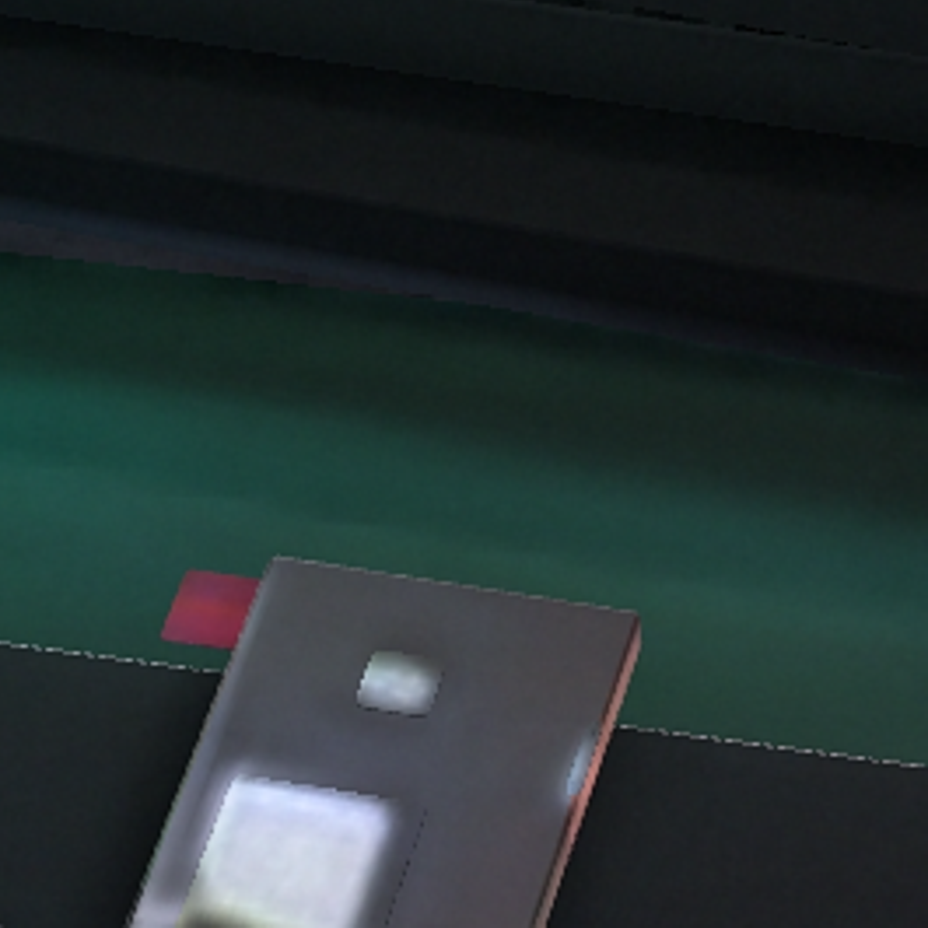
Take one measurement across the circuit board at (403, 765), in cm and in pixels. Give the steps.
Real span: about 3.6 cm
Opposite edges: (199, 741), (591, 788)
Span in the image = sqrt((591 - 199)^2 + (788 - 741)^2) = 395 px
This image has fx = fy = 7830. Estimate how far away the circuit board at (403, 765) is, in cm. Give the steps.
Distance from the camera = focal length * real span / span in the image = 7830 * 3.6 / 395 = 71.4 cm
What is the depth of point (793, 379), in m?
0.783
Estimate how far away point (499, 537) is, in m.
0.771
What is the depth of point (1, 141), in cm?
76.9
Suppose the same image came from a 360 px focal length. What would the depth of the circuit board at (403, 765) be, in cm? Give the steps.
Distance from the camera = focal length * real span / span in the image = 360 * 3.6 / 395 = 3.3 cm
